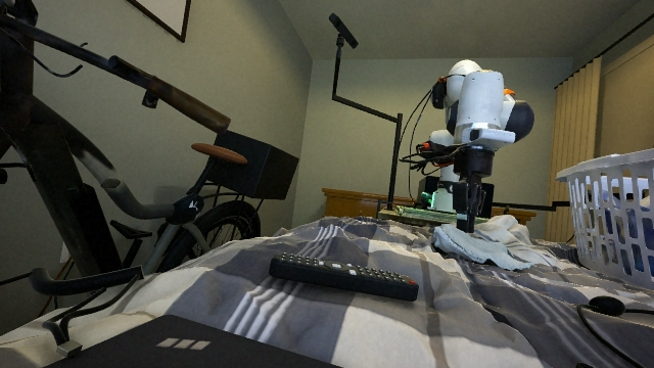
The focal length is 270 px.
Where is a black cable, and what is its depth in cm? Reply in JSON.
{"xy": [610, 303], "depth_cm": 29.1}
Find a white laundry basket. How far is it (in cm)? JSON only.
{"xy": [646, 167], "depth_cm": 47.0}
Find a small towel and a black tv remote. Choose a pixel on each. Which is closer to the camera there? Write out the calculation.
Small towel: pixel (442, 235), depth ≈ 52.8 cm
Black tv remote: pixel (398, 286), depth ≈ 29.7 cm
Depths: 29.7 < 52.8
Closer: black tv remote
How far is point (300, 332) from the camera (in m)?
0.236
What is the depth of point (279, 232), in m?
0.614
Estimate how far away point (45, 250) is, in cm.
96.6
